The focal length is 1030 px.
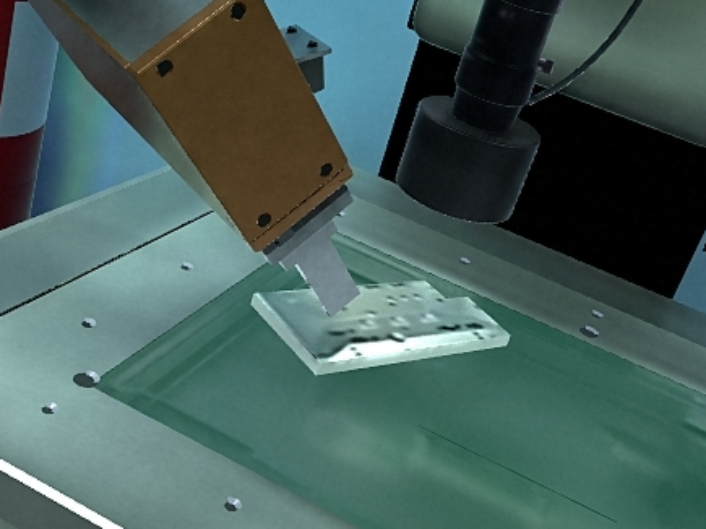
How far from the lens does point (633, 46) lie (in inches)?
25.11

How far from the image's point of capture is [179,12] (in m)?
0.30

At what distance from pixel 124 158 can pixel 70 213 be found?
72.6cm

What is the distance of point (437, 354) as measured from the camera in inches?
20.14

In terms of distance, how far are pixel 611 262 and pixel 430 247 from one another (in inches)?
6.16

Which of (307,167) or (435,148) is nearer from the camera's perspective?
(307,167)

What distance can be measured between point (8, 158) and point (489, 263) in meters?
0.70

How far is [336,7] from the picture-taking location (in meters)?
1.09

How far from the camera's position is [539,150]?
0.71m

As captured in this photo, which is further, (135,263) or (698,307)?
(698,307)

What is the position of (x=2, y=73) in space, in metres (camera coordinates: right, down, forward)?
(-0.369, -0.201, 1.082)

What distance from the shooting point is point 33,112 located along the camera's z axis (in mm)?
1142

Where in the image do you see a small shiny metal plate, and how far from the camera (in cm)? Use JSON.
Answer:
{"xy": [380, 313], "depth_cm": 52.1}

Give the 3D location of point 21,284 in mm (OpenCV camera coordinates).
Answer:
(-151, 9, 468)

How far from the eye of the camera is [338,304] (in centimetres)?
42.3

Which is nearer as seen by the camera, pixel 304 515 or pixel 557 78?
pixel 304 515

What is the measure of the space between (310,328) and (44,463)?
6.14 inches

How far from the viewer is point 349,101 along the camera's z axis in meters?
1.12
